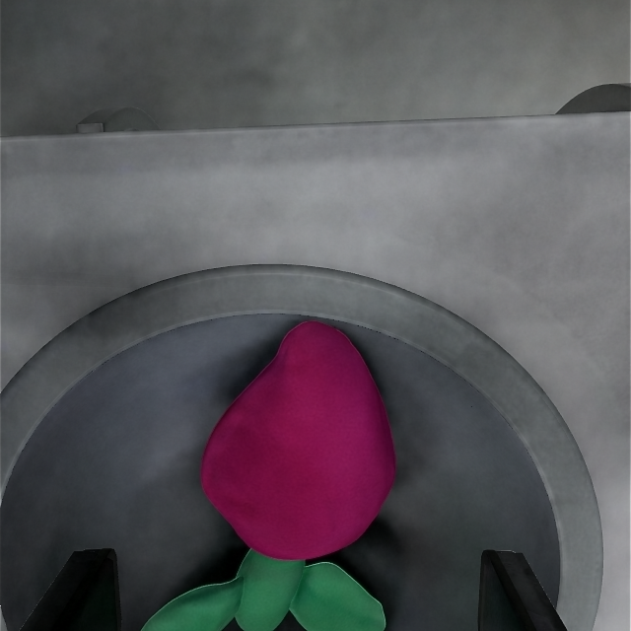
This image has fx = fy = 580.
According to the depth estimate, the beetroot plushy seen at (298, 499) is 16 cm from the camera.
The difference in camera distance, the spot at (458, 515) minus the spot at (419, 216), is 6 cm.
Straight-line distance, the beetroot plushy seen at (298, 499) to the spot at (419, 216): 9 cm.
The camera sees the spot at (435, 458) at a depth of 19 cm.
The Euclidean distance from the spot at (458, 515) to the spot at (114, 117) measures 21 cm.
